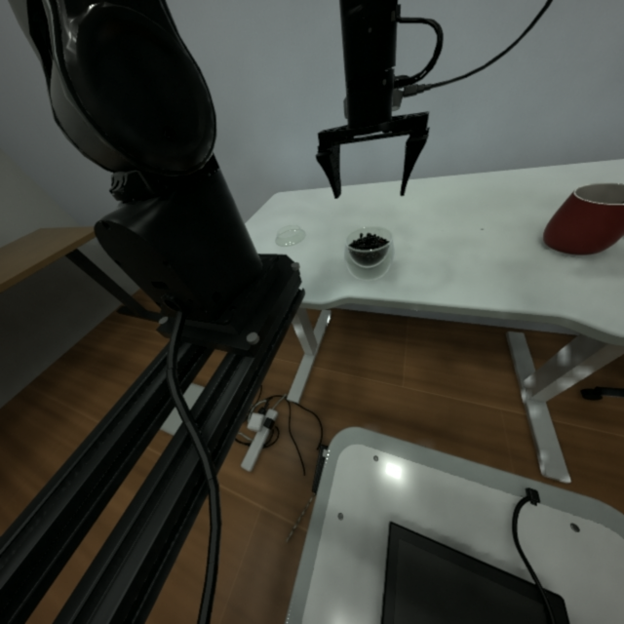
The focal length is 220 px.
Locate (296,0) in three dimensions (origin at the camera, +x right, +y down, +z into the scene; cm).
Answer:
(-3.9, -80.3, 55.7)

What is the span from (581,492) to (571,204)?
0.932 metres

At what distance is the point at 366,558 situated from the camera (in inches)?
14.21

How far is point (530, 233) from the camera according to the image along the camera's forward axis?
1.432 ft

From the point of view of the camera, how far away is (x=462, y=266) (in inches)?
16.28

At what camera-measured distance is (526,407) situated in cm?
85.4

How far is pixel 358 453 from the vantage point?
45.9cm

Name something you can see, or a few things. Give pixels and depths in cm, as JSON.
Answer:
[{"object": "clear coffee cup", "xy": [374, 264], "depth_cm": 39.3}, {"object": "red cup", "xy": [593, 219], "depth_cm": 33.3}, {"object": "table legs", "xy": [548, 377], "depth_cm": 76.5}, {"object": "clear shallow disc", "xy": [290, 238], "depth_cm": 58.2}, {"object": "power strip", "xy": [266, 430], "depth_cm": 97.8}]

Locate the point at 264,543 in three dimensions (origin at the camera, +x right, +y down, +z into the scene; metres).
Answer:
(-0.165, 0.810, 0.756)

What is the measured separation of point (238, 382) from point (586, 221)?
55.2cm

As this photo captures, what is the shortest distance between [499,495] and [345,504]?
270mm

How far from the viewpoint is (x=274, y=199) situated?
2.844ft

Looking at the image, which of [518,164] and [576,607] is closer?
[576,607]

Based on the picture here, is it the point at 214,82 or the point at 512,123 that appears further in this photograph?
the point at 214,82

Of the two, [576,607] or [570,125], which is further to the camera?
[570,125]

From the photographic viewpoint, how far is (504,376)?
0.954 metres

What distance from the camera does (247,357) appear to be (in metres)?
0.182

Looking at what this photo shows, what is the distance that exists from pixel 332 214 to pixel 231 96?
0.570m
